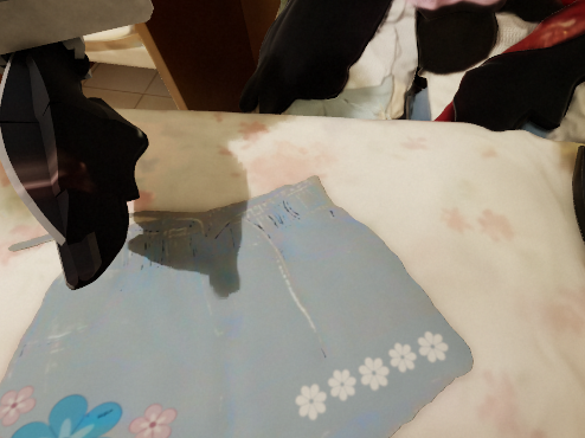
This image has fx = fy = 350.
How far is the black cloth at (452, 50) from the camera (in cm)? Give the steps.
Physical span ≈ 11.9 cm
Edge pixels: (418, 51), (491, 49)
Span in the image = √((491 − 418)² + (51 − 49)²) = 73 px
Depth = focal length × physical span / span in the image = 350 × 11.9 / 73 = 57.1 cm
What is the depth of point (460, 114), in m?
0.489
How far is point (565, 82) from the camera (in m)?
0.528
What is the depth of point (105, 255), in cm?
24.6
